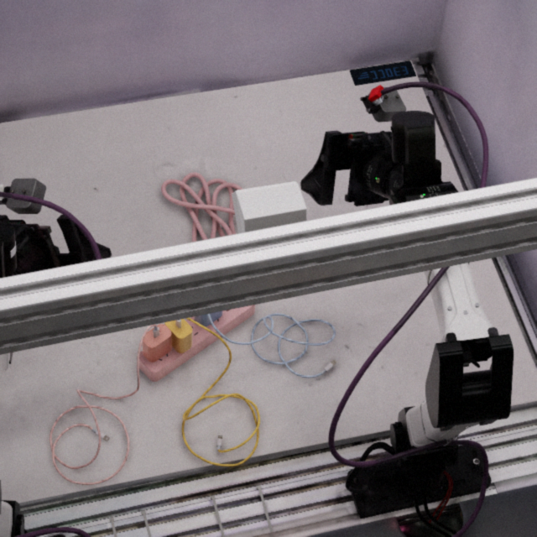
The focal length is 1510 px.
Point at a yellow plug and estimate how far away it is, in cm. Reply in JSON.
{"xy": [183, 337], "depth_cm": 222.7}
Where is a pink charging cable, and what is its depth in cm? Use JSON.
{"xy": [105, 436], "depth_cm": 220.2}
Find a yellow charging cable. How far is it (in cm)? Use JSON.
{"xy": [219, 440], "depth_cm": 220.4}
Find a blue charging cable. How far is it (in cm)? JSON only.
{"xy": [331, 364], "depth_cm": 227.7}
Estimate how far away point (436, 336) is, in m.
2.331
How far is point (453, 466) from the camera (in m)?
2.188
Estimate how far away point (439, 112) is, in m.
2.615
